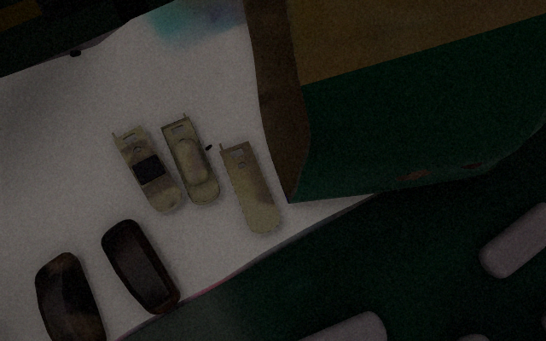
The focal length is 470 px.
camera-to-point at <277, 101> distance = 53.6 cm
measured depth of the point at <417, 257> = 48.8 cm
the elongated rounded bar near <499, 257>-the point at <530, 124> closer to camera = the point at <530, 124>
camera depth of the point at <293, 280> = 47.9 cm
